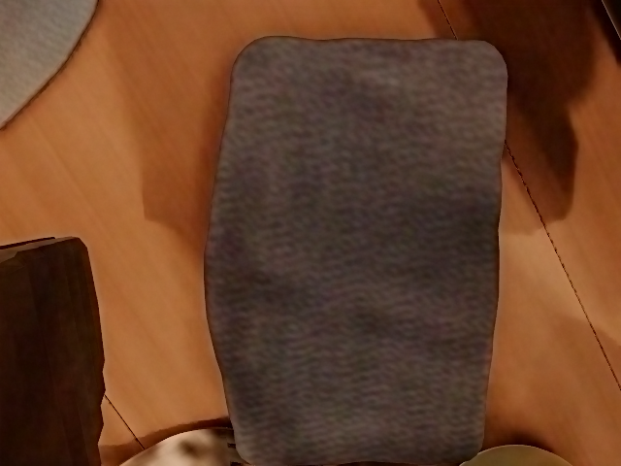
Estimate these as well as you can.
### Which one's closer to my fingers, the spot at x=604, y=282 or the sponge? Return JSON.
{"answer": "sponge"}

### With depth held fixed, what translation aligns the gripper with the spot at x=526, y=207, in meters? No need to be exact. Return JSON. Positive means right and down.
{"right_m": 0.05, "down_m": -0.01}

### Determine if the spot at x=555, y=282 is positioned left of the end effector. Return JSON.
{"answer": false}

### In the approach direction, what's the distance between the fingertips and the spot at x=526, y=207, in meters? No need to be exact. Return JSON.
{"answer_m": 0.04}

